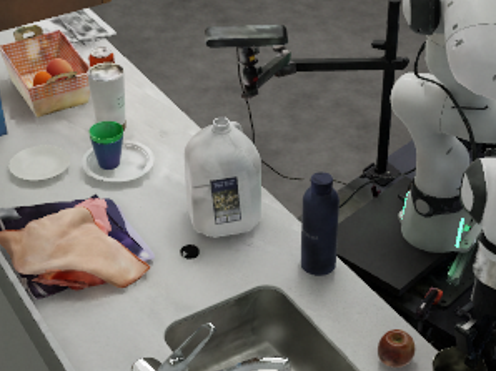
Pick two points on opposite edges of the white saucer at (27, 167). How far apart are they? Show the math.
Physical size ≈ 14.2 cm
Edge pixels: (9, 168), (69, 157)
Size in pixels = √((69 - 9)² + (168 - 157)²) = 61 px
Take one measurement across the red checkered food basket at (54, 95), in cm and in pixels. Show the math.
Physical size ≈ 18.8 cm
Edge pixels: (16, 89), (76, 49)
Size in pixels = √((76 - 16)² + (89 - 49)²) = 72 px
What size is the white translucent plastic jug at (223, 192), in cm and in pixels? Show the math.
Physical size ≈ 25.1 cm
Edge pixels: (223, 118), (223, 236)
Size in pixels = 236 - 118 = 118 px
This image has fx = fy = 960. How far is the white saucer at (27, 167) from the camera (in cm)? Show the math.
Distance from the camera = focal length · physical size / size in pixels = 960 · 14.2 / 61 = 223.5 cm
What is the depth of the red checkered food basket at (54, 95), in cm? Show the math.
Distance from the camera = focal length · physical size / size in pixels = 960 · 18.8 / 72 = 250.7 cm
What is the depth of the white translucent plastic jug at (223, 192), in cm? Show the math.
Distance from the camera = focal length · physical size / size in pixels = 960 · 25.1 / 118 = 204.2 cm
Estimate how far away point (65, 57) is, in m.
2.61
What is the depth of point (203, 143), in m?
1.97
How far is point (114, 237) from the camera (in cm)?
203.9
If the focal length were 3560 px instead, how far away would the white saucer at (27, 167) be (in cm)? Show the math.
Distance from the camera = focal length · physical size / size in pixels = 3560 · 14.2 / 61 = 828.7 cm
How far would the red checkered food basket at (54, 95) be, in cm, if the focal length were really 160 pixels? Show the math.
Distance from the camera = focal length · physical size / size in pixels = 160 · 18.8 / 72 = 41.8 cm
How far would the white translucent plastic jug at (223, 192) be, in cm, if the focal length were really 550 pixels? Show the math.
Distance from the camera = focal length · physical size / size in pixels = 550 · 25.1 / 118 = 117.0 cm
